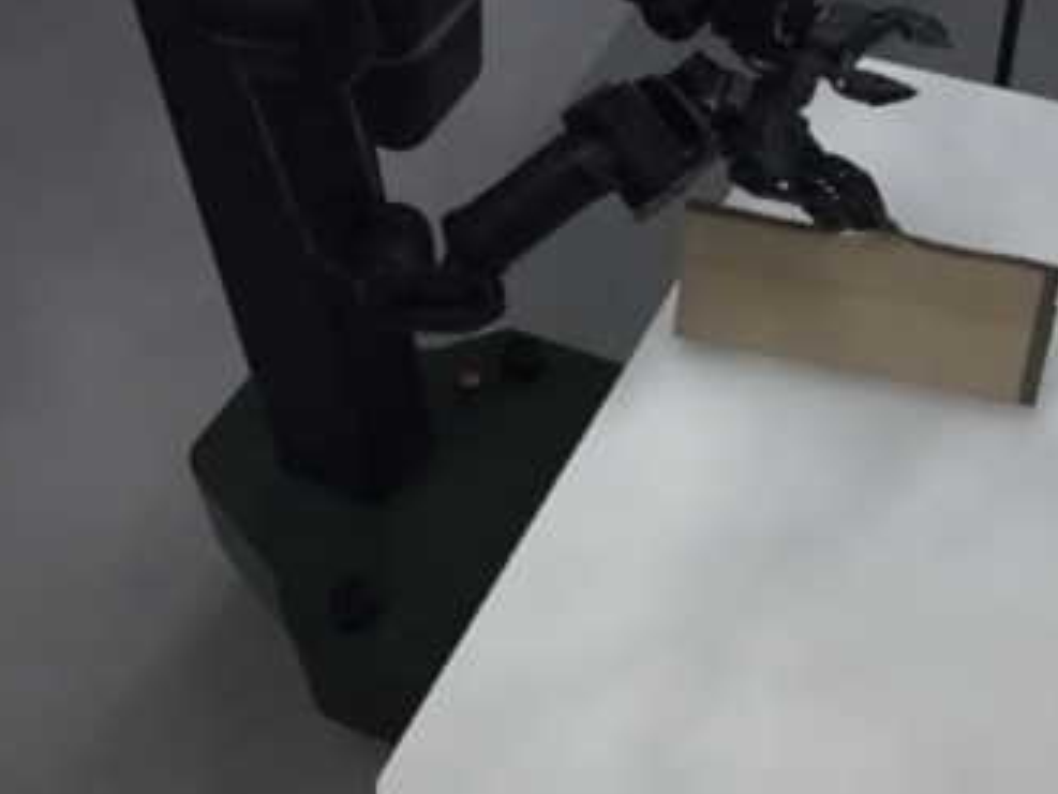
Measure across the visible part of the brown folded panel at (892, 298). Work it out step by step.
Physical size ~ 39.8 cm
Edge pixels: (681, 257), (1050, 330)
Size in the image = sqrt((1050 - 681)**2 + (330 - 257)**2) = 376 px
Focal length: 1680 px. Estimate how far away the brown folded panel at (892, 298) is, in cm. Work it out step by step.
Distance = focal length * physical size / size in the image = 1680 * 39.8 / 376 = 177.8 cm
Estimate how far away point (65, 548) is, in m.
2.697
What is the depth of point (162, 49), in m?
1.826
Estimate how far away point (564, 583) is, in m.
1.667
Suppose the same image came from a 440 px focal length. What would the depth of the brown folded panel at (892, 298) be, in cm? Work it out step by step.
Distance = focal length * physical size / size in the image = 440 * 39.8 / 376 = 46.6 cm
